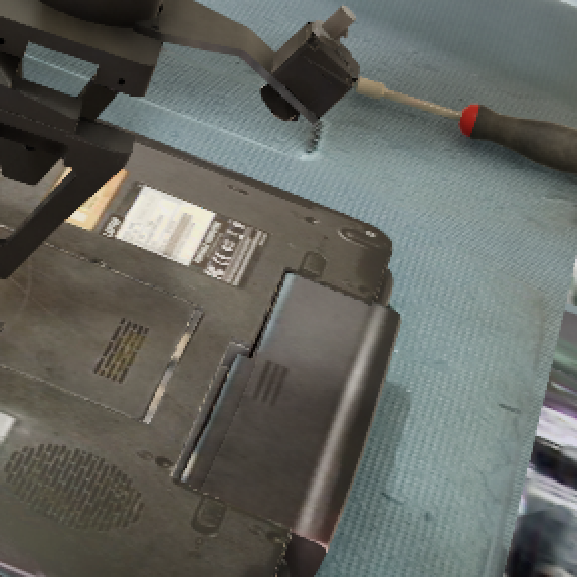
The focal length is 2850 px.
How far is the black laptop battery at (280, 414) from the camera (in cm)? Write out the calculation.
Real size: about 5.9 cm
Opposite edges: (222, 388), (363, 452)
Apparent size = sqrt((363 - 222)^2 + (452 - 388)^2) = 155 px
Distance = focal length * real size / apparent size = 2850 * 5.9 / 155 = 108.5 cm
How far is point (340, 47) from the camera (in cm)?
106.9
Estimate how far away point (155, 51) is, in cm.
103.0
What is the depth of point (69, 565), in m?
0.945
